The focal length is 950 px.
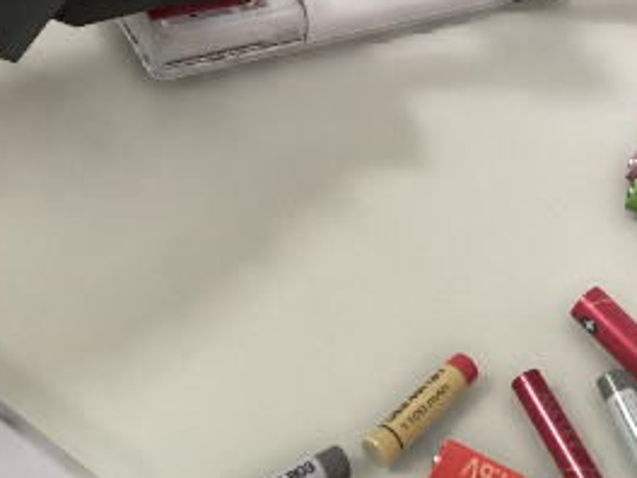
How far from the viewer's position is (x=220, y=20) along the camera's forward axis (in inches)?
14.28

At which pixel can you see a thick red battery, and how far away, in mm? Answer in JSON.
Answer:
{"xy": [602, 312], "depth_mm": 308}

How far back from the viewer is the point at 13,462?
0.882 feet

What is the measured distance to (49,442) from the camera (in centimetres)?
27.3

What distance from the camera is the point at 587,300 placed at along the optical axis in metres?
0.311

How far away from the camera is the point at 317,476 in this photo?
10.45 inches

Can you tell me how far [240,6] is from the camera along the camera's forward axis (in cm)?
39.0

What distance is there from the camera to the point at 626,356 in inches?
11.95
